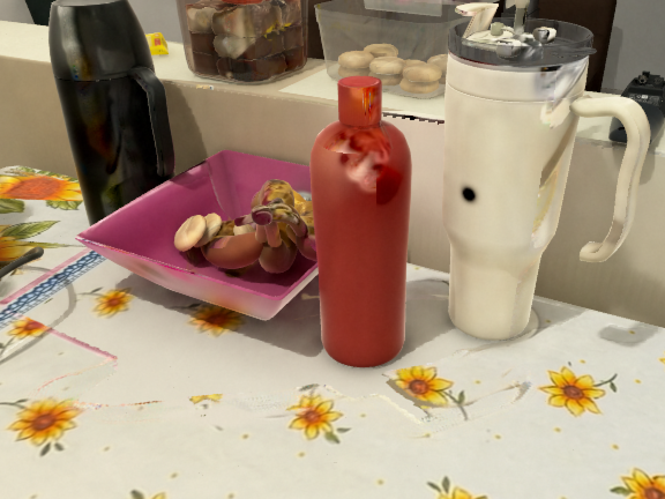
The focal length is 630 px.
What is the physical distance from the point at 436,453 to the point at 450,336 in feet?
0.45

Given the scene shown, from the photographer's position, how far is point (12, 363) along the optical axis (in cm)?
56.8

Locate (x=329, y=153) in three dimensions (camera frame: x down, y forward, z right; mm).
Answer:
(-69, 453, -2)

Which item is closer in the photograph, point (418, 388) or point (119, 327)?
point (418, 388)

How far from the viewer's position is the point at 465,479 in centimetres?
43.9

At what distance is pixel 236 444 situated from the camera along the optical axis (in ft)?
1.56

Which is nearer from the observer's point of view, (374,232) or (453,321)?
(374,232)

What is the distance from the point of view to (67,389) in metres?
0.54

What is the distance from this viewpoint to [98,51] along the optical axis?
0.63 meters

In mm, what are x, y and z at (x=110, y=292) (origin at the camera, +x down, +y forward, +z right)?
(45, 659, -228)

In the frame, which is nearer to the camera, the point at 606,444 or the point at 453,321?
the point at 606,444

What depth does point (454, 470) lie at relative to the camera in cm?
44.6

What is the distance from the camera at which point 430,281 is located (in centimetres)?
65.5

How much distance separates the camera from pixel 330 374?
1.764 ft

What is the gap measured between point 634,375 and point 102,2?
1.996ft

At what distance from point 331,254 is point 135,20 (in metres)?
0.36

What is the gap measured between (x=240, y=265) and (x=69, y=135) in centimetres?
23.9
